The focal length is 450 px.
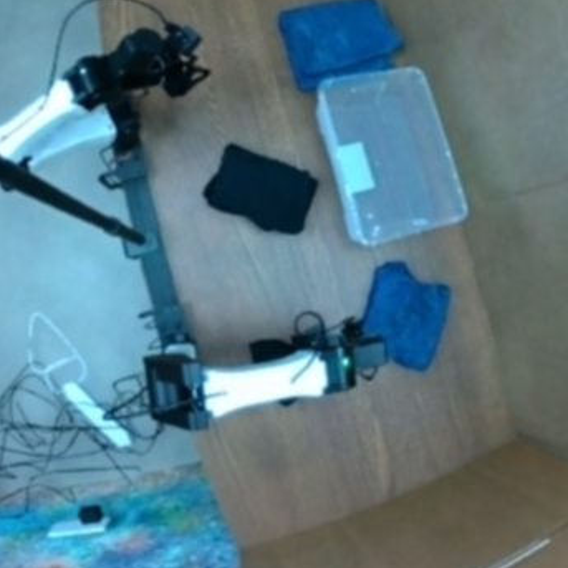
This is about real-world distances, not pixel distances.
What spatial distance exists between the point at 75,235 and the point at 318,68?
1.24 meters

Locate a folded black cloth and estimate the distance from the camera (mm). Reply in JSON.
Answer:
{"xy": [247, 191], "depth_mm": 987}

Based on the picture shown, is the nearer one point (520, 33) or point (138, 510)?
point (520, 33)

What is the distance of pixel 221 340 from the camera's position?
1.05m

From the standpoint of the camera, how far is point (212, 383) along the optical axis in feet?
1.89

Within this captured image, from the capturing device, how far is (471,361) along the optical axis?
3.698ft

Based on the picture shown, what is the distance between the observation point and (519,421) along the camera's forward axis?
1116 mm

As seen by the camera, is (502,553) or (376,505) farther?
(376,505)

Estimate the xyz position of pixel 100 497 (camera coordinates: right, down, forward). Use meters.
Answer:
(-0.721, 0.861, 1.568)

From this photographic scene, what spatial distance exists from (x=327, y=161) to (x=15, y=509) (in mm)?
1801

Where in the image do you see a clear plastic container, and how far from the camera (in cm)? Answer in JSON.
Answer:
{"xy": [366, 144], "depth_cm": 108.0}

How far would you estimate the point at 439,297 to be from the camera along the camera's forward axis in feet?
3.55

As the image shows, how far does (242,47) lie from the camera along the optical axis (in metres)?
1.05

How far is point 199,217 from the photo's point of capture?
1041 millimetres

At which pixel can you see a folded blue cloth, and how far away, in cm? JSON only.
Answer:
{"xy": [404, 330], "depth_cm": 106.3}

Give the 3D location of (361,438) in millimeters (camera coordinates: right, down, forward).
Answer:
(188, 393, 1092)

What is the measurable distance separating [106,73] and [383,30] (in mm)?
735

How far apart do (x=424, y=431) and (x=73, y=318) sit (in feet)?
4.54

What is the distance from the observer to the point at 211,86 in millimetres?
1040

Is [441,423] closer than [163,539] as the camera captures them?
Yes
